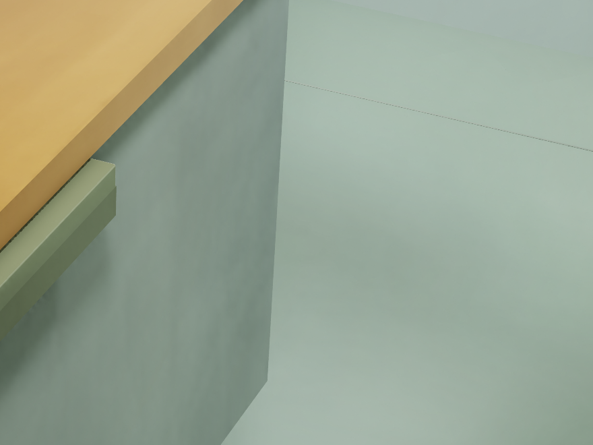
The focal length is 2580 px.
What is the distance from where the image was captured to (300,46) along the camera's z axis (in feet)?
7.827

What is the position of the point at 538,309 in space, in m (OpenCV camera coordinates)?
(0.189, 0.068, 2.021)

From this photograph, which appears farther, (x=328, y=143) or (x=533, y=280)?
(x=328, y=143)

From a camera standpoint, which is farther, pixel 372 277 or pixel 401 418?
pixel 372 277

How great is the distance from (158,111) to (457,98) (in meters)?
1.123

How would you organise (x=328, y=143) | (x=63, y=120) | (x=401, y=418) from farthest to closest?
(x=328, y=143) > (x=401, y=418) > (x=63, y=120)

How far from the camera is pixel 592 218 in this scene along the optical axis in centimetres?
214.6

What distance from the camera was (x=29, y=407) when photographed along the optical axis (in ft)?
3.762

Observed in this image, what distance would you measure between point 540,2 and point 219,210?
1.111m

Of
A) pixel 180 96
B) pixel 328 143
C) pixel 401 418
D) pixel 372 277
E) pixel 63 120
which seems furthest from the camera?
pixel 328 143

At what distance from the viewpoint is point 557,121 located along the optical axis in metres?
2.287

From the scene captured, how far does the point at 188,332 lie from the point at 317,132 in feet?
3.051

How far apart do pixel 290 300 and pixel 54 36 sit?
84.9cm

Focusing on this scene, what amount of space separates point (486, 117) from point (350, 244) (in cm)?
25.8

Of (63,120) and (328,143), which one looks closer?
(63,120)

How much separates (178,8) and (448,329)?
0.814 metres

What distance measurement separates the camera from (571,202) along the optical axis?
2.166m

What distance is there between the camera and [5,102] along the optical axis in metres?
1.127

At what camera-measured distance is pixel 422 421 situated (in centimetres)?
188.2

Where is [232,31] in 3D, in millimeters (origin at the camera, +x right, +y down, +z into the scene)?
(-32, -95, 1286)

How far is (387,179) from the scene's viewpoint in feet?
7.164

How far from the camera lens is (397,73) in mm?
2350

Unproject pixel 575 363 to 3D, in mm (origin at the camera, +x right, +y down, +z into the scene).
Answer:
(212, 107, 1958)
